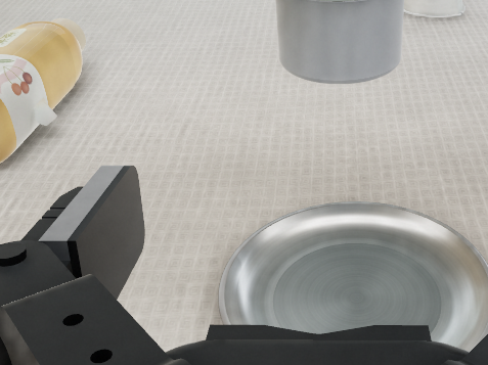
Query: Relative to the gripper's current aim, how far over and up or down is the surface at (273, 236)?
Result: Roughly 1.2 inches left and 4.5 inches down.
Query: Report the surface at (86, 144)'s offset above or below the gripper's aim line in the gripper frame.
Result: The up/down offset of the surface at (86, 144) from the tool axis, in gripper coordinates, is 4.2 inches down.
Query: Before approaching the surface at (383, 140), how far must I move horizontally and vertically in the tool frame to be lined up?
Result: Move the gripper 1.6 inches right and 4.0 inches down.
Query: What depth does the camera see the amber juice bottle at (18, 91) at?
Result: That's 17.9 inches.
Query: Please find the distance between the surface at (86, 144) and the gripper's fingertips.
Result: The gap is 14.4 inches.
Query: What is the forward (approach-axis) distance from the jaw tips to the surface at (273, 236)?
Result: Still 7.1 inches.
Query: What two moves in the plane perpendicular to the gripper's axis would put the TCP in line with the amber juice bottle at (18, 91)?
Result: Shift 8.6 inches left and 2.5 inches down.
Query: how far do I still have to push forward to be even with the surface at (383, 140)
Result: 11.8 inches in the pointing direction.
